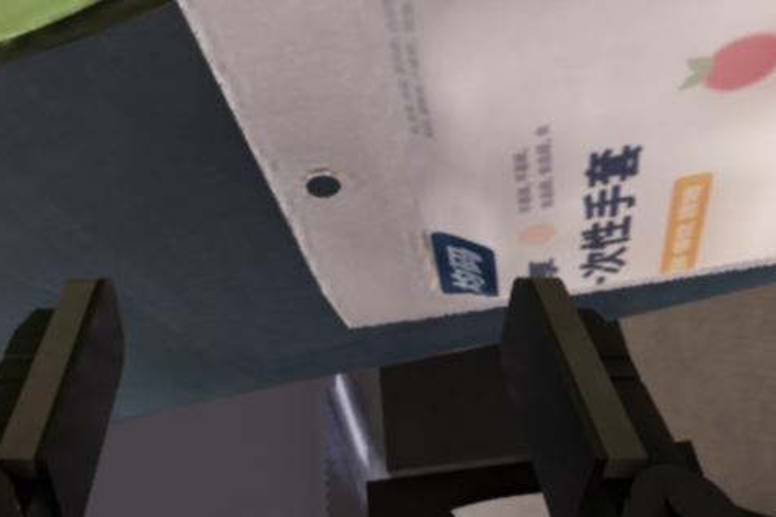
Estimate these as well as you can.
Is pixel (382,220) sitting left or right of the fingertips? Right.
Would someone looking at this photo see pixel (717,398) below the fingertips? Yes.
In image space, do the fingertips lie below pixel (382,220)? Yes.
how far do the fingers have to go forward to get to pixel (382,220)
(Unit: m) About 0.085 meters.
